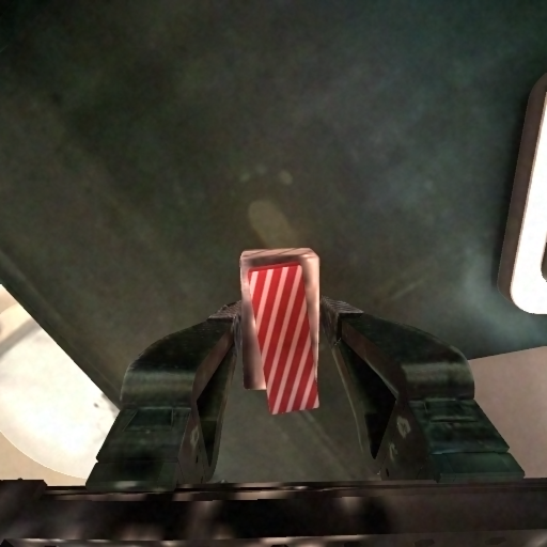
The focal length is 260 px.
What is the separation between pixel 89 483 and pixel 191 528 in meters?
0.025

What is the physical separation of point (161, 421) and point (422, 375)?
0.232ft

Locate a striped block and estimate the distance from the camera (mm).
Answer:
[291, 348], 121 mm

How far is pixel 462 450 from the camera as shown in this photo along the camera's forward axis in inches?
2.44

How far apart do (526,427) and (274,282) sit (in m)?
0.175

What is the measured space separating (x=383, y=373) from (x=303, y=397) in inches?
2.22

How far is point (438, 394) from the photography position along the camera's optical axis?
0.072m

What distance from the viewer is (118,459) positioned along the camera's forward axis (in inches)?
2.42

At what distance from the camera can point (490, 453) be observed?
62 millimetres

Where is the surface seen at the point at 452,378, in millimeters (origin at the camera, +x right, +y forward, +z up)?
(49, 72, -29)

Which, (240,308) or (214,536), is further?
(240,308)

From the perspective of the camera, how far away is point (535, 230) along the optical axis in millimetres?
164

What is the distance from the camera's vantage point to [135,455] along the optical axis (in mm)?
61

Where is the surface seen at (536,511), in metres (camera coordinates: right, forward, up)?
(0.054, 0.054, -0.049)

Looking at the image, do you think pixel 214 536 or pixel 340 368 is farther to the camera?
pixel 340 368

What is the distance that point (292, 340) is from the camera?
120mm

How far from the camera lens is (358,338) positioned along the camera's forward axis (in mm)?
99

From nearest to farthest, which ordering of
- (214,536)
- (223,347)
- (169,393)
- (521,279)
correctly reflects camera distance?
1. (214,536)
2. (169,393)
3. (223,347)
4. (521,279)
